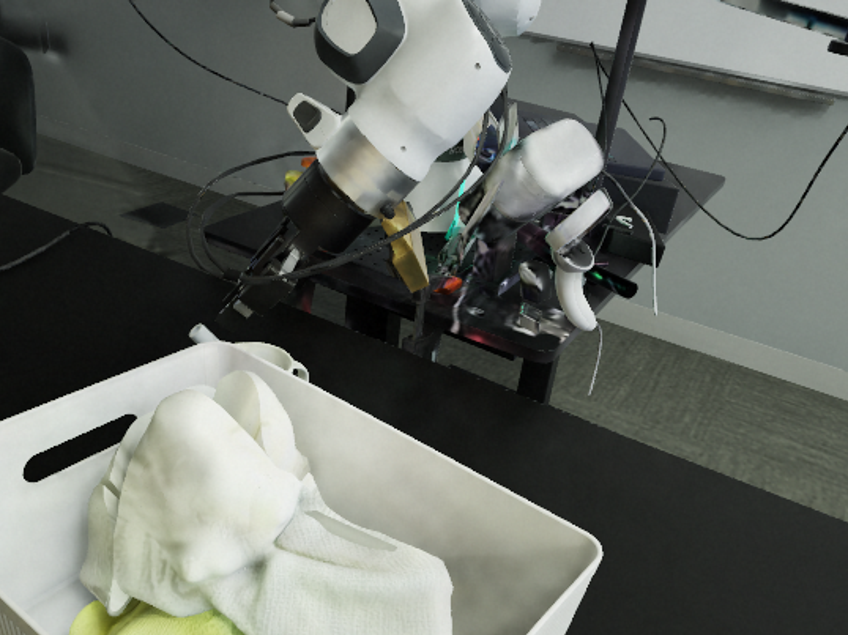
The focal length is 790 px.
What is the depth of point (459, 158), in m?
1.184
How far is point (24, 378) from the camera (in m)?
0.900
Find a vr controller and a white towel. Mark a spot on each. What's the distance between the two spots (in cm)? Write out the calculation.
Vr controller: pixel (580, 221), depth ≈ 97.0 cm
White towel: pixel (317, 590), depth ≈ 56.0 cm
Gap across the image ≈ 44.0 cm
Depth gap = 97.0 - 56.0 = 41.0 cm
Total distance = √(gap across the image² + depth gap²) = √(44.0² + 41.0²) = 60.1 cm
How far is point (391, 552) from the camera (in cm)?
58.8
